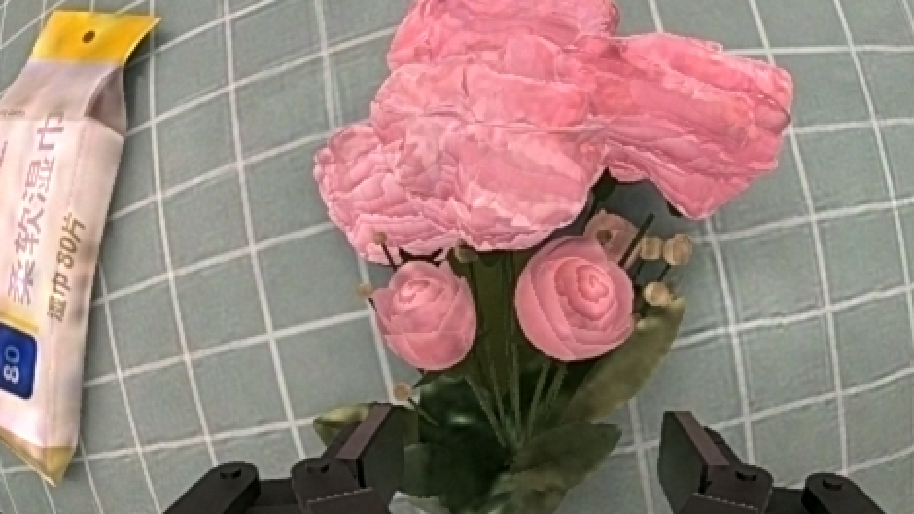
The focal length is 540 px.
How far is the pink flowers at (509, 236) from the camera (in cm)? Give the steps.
True size ≈ 13.1 cm
Edges: (333, 134), (676, 333)
Size in the image = √((676 - 333)² + (333 - 134)²) = 397 px
Depth = focal length · true size / size in the image = 540 · 13.1 / 397 = 17.8 cm
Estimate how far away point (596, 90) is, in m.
0.110
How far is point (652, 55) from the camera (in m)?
0.105
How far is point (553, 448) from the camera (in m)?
0.178
